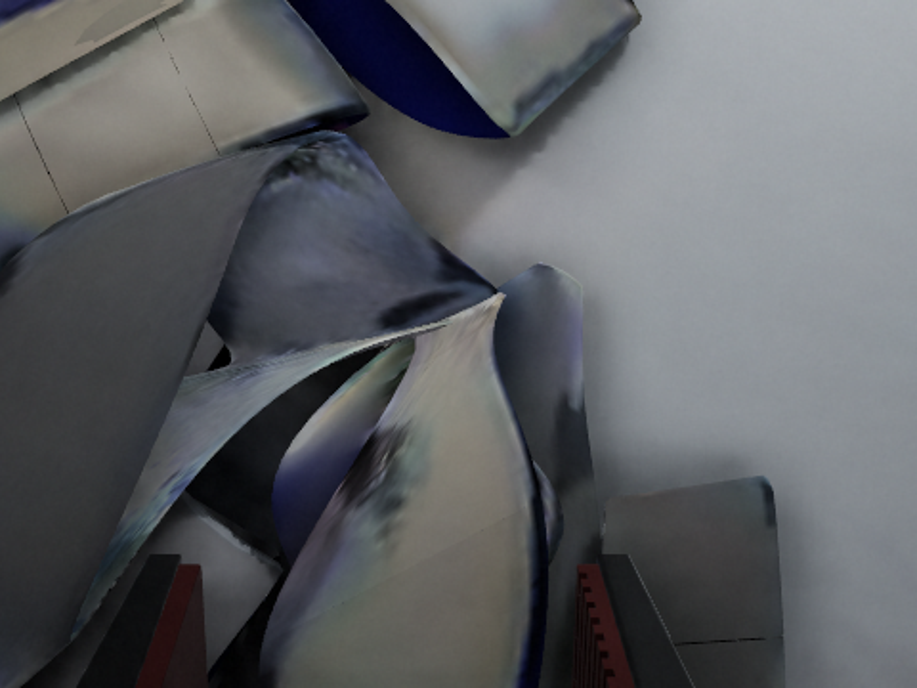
1. Am I to the right of the spot at pixel (239, 490), meaning I should slide left? Return JSON.
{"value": true}
2. How far is the spot at pixel (172, 60) from the end effector fingertips, in centimeters? Return JSON.
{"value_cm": 9.3}
3. Along the gripper frame's vertical axis, how far is the spot at pixel (146, 21) from where the gripper points, in centimeters? Return JSON. Use signs: + is up.
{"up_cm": 8.2}
4. For the next grasp on the spot at pixel (146, 21), shift left or shift right? Return JSON.
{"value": "left"}
5. In gripper-forward terms, how far away is the spot at pixel (239, 490) from the tips, in centimeters? Return JSON.
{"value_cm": 5.0}
6. How much farther forward along the gripper's axis is the spot at pixel (146, 21) than the fingertips, in centimeters? Return JSON.
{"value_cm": 4.5}
